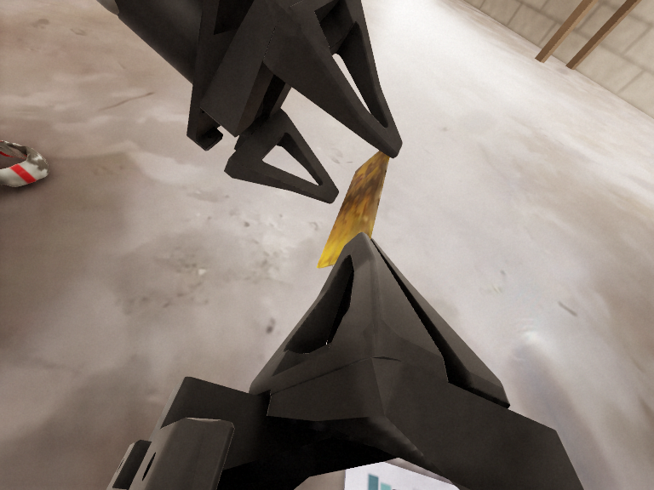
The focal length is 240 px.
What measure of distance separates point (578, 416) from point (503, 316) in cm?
14.0

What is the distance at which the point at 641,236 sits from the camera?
662 millimetres

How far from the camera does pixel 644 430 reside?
334 mm

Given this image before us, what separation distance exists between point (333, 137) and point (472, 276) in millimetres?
385

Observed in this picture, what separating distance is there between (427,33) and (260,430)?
1.815 m

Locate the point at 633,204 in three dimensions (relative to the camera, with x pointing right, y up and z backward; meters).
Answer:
(0.986, 0.130, -0.774)

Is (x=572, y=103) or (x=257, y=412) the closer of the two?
(x=257, y=412)

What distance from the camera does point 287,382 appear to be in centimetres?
6.5

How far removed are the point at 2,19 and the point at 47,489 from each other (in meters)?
0.751

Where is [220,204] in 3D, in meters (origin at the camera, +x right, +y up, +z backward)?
(-0.154, 0.058, -0.348)

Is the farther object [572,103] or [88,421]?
[572,103]

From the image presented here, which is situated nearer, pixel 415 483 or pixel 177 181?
pixel 415 483

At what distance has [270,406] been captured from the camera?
0.067m

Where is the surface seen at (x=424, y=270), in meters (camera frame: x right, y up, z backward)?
(0.156, -0.040, -0.385)

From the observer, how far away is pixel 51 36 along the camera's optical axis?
0.451 meters

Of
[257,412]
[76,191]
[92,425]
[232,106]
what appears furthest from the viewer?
[76,191]

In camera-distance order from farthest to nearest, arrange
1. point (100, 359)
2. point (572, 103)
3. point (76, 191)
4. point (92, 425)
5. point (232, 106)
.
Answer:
1. point (572, 103)
2. point (76, 191)
3. point (100, 359)
4. point (92, 425)
5. point (232, 106)

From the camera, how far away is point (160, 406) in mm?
215

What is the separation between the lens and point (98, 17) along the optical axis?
527 mm

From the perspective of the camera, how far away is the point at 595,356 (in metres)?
0.384

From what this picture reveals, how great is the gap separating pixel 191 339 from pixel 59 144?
0.337 m

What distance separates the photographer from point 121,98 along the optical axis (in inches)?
16.19

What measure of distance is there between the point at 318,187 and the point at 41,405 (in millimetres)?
285
